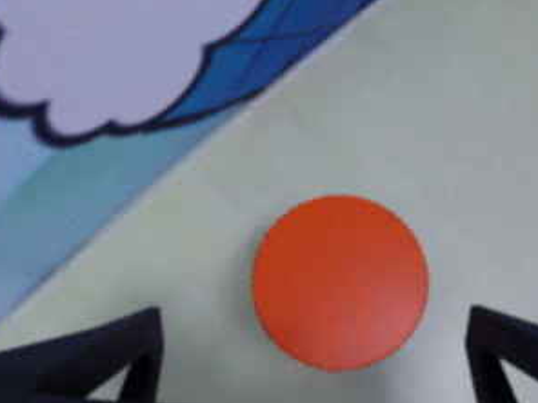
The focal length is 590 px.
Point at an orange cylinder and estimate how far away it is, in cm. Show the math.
Pixel: (349, 258)
Endpoints: (254, 299), (427, 265)
Size in the image = √((427 - 254)² + (299 - 265)²) = 176 px
Real size ≈ 5.1 cm
Distance from the camera = focal length × real size / size in the image = 590 × 5.1 / 176 = 17.1 cm
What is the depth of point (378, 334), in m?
0.162
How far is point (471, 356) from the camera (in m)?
0.159
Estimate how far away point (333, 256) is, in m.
0.168
